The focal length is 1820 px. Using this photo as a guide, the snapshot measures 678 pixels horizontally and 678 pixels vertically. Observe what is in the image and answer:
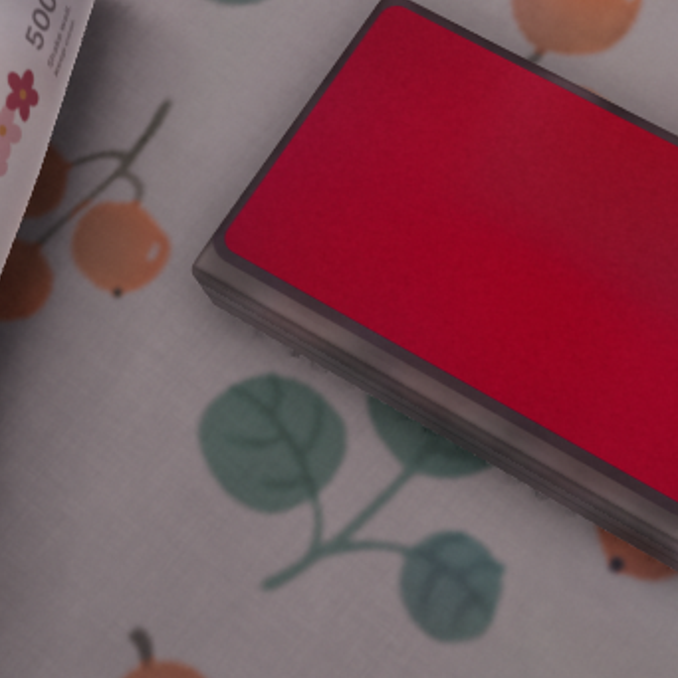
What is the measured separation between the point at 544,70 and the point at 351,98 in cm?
4.2

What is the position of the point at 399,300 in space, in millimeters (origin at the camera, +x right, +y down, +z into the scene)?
(13, -8, 381)

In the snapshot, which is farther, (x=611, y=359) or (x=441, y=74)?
(x=441, y=74)

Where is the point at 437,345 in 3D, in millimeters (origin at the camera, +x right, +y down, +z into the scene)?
(20, 1, 377)

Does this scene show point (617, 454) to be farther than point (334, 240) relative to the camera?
No

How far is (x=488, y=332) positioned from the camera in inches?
14.82

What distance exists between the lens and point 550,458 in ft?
1.198

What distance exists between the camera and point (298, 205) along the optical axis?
392 mm

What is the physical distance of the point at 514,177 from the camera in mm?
388

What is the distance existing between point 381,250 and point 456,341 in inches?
1.04

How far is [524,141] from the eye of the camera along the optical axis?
15.38 inches

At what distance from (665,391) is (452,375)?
44mm

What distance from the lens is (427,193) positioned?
0.389 metres

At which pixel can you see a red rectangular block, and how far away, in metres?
[607, 268], 0.378 metres

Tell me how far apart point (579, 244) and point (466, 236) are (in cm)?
2.4

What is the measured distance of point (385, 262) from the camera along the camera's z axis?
38.5 centimetres

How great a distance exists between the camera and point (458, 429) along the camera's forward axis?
1.221ft
